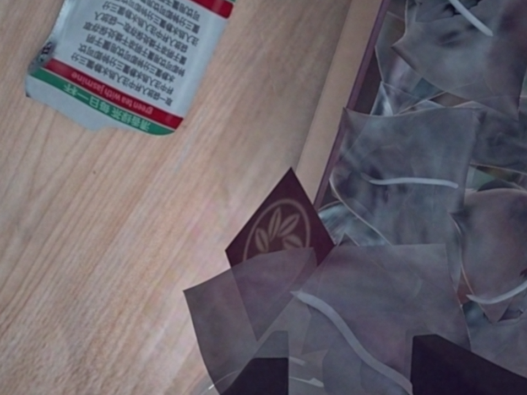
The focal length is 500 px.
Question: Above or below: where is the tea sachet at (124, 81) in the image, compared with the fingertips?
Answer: above

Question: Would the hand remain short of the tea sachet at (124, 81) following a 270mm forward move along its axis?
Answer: no

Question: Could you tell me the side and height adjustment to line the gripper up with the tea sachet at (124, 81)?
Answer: 71mm to the left, 42mm up

